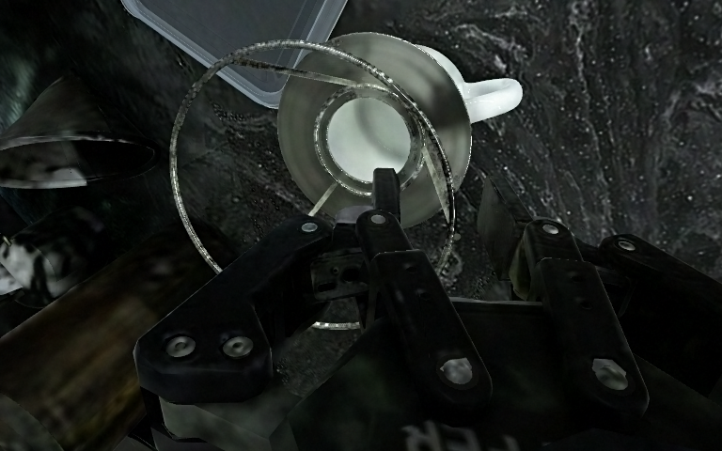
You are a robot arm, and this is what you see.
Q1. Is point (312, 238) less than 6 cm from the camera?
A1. no

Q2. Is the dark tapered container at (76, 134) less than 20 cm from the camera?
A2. no

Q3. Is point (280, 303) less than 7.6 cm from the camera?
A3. no

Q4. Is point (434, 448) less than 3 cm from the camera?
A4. no

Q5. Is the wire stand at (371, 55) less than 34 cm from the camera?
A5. yes

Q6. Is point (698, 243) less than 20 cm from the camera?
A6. no

